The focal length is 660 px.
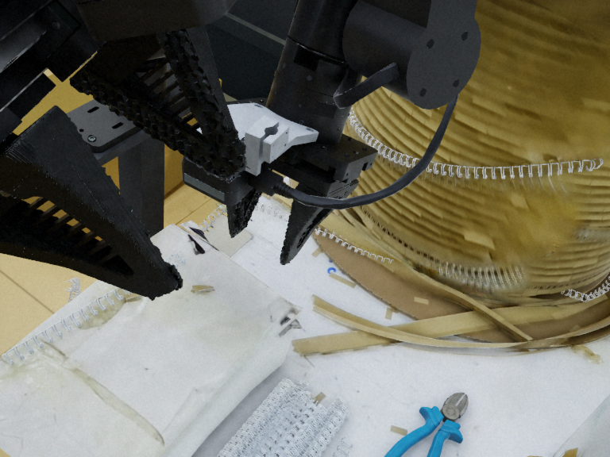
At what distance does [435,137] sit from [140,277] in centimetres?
27.1

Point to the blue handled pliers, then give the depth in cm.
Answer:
[460,400], 69.3 cm

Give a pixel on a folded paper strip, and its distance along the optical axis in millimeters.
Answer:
(336, 311), 753 millimeters

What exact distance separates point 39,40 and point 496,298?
26.44 inches

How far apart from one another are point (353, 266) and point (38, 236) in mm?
598

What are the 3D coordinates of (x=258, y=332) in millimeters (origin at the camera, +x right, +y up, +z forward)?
(-41, -92, 591)

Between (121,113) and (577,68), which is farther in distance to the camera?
(577,68)

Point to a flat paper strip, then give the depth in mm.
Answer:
(452, 328), 756 mm

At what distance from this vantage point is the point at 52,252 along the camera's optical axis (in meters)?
0.223

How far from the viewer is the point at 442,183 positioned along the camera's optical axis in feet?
2.315

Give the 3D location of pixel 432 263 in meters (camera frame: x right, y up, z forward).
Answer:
(0.150, -0.041, 0.780)

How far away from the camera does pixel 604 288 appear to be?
834 millimetres

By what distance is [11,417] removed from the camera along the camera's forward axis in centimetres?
50.8

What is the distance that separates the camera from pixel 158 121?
28.1 centimetres

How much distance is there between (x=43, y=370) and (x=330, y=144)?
0.299m

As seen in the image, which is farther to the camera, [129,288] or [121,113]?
[121,113]

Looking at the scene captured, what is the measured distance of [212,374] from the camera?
55.7 cm

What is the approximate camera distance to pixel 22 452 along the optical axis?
0.493 meters

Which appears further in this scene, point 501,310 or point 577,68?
point 501,310

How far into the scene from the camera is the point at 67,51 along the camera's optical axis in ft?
0.681
